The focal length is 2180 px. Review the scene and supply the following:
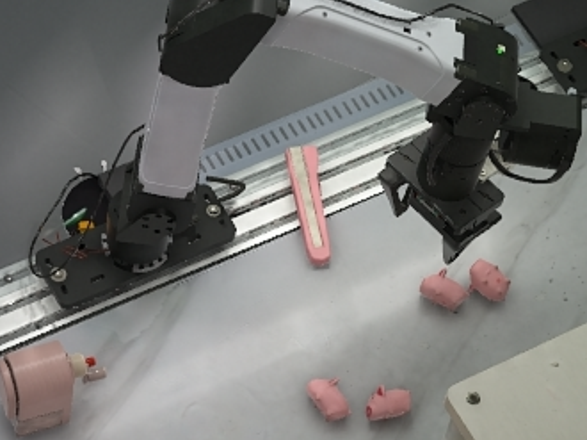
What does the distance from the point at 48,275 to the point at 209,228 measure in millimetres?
186

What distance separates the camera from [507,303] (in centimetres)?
222.9

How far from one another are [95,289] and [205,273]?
11.8 centimetres

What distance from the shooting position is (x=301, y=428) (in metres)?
2.13

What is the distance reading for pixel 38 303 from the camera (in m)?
2.17

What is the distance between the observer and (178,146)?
79.12 inches

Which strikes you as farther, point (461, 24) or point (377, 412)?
point (377, 412)

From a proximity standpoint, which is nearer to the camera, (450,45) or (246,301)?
(450,45)

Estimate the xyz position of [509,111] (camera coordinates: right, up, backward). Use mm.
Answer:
(188, 94, -1911)

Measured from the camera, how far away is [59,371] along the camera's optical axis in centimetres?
203.4

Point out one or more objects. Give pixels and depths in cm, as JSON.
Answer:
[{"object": "pink box cutter", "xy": [312, 200], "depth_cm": 225.5}, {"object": "pink pig toy", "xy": [479, 278], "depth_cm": 221.1}]

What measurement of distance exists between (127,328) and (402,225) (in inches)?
12.35

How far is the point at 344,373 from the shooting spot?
7.101ft

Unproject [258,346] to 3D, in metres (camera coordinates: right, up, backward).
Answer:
(-0.034, -0.126, -2.170)

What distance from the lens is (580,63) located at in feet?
7.81

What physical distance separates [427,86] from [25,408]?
0.49 metres

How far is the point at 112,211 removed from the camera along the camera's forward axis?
2145 mm
